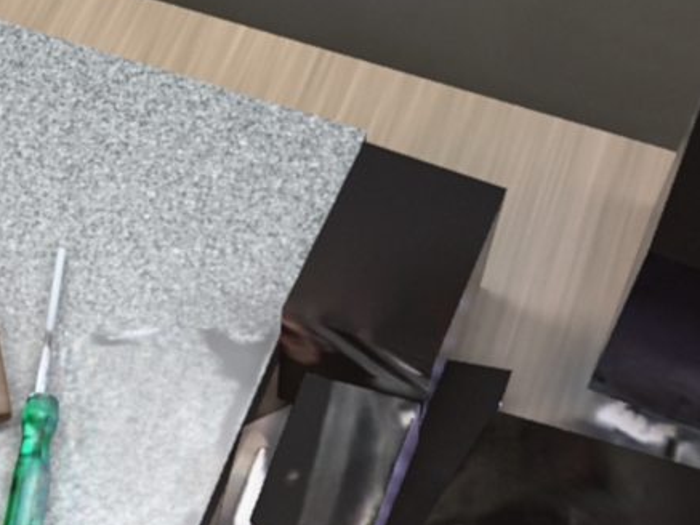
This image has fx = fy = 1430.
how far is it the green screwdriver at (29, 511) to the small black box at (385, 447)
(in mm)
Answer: 191
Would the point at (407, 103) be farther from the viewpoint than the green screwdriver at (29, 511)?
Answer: Yes
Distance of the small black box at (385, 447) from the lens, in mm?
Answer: 727
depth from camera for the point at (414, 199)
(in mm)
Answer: 789
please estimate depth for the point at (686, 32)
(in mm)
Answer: 1345
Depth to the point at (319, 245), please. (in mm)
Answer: 769
